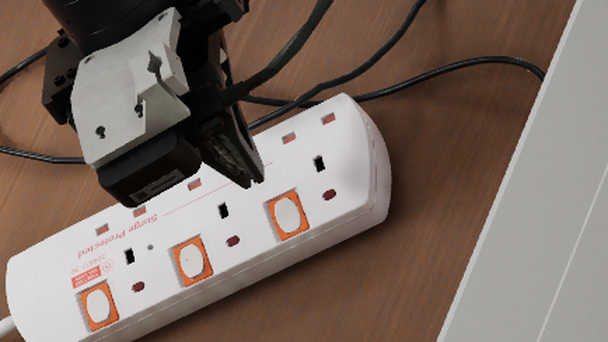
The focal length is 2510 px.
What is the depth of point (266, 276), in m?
1.252
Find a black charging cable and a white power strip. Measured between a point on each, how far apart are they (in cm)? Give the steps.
Black charging cable: pixel (301, 103), depth ~ 124.5 cm
White power strip: pixel (250, 240), depth ~ 123.7 cm
Offset in the image plane ~ 7.3 cm
Depth offset = 124.5 - 123.7 = 0.8 cm
Total distance = sqrt(offset in the image plane**2 + depth offset**2) = sqrt(7.3**2 + 0.8**2) = 7.3 cm
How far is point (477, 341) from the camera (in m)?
0.743
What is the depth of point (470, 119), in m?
1.239
